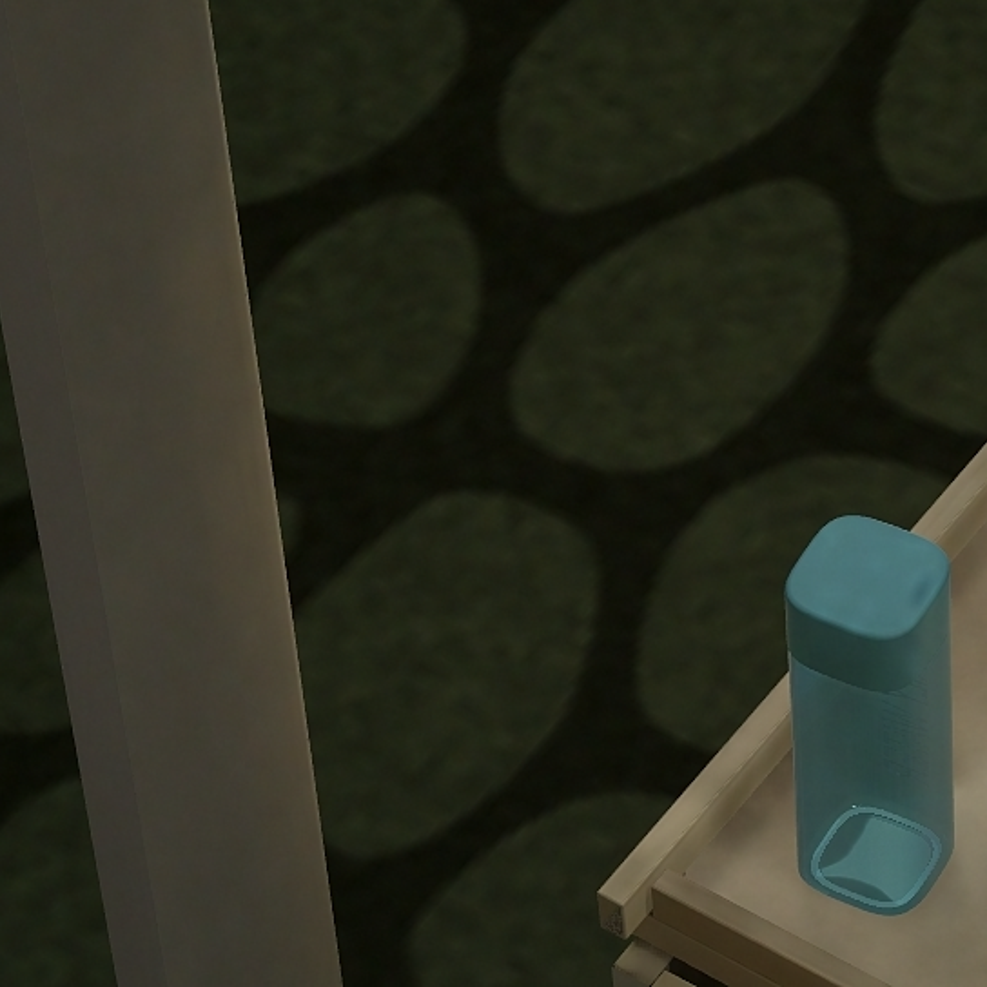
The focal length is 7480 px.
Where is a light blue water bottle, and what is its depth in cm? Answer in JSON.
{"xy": [866, 837], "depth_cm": 322.7}
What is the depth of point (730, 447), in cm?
460.7
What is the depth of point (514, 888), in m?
4.398
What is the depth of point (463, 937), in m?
4.377
